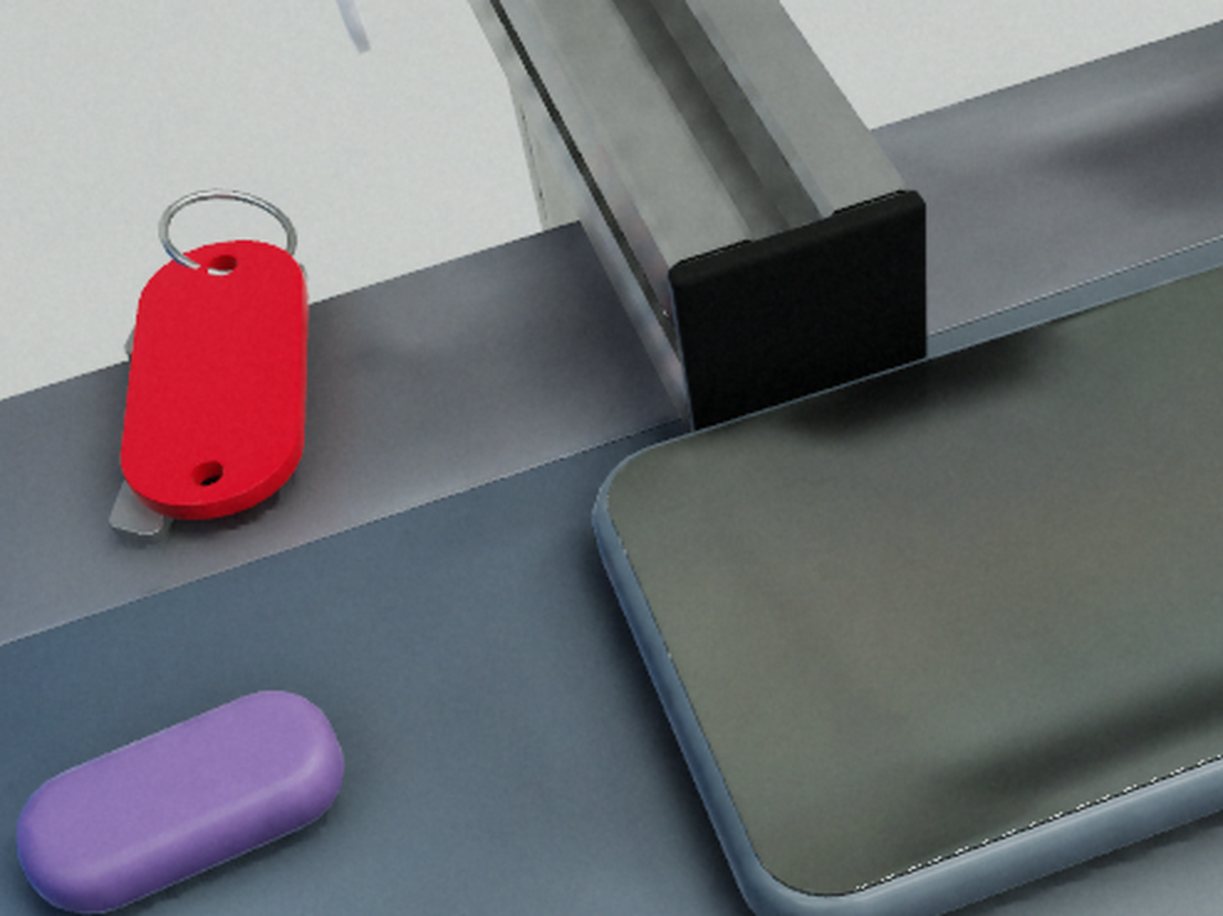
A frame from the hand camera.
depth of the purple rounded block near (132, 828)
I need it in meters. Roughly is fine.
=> I'd estimate 0.18 meters.
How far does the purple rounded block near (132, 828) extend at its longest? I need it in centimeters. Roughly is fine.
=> 3 centimeters, roughly.
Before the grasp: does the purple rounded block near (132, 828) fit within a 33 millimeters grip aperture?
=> yes
